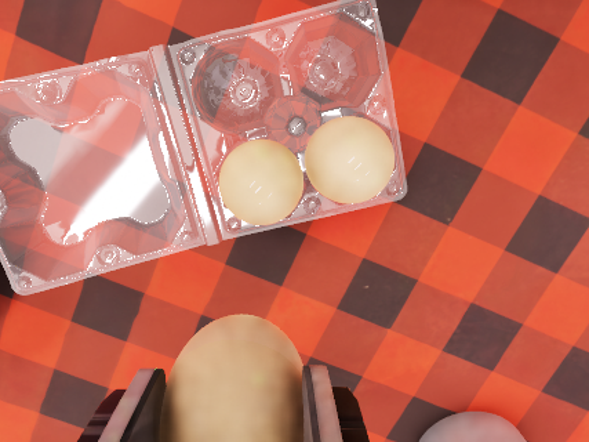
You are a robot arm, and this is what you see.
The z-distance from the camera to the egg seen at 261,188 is 181 millimetres.
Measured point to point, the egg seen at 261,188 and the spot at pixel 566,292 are 227 millimetres apart.
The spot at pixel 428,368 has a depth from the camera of 288 millimetres.
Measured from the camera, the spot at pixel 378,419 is 297 millimetres away.
